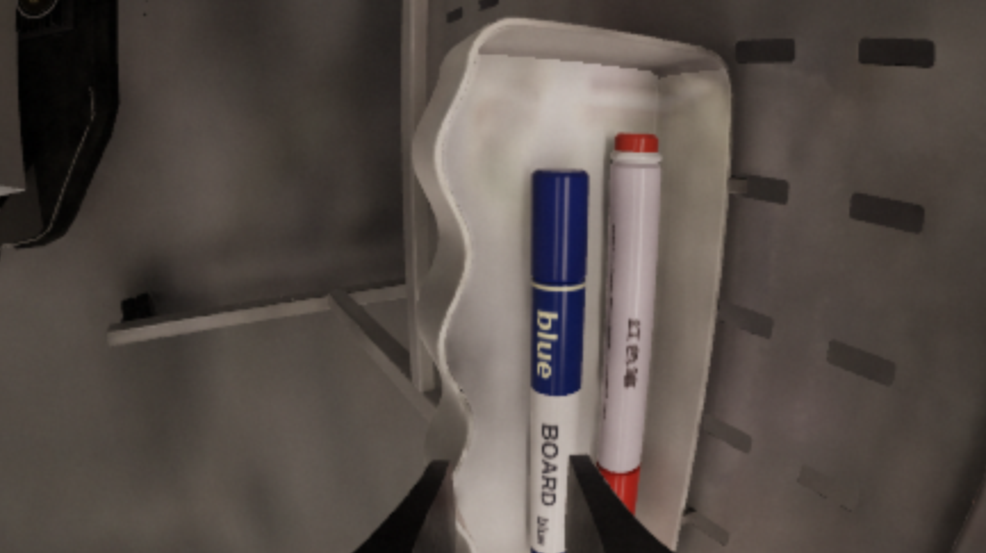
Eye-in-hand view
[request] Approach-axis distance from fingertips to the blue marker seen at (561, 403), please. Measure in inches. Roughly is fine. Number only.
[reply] 2
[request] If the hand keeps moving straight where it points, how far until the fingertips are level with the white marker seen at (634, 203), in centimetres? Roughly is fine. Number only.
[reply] 6
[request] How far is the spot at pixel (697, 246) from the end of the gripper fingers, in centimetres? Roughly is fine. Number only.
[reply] 10
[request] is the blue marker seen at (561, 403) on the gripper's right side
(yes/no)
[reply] Yes.
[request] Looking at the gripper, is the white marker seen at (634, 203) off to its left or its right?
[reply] right
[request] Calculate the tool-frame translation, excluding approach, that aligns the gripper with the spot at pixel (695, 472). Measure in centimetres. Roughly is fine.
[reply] right 7, then down 4
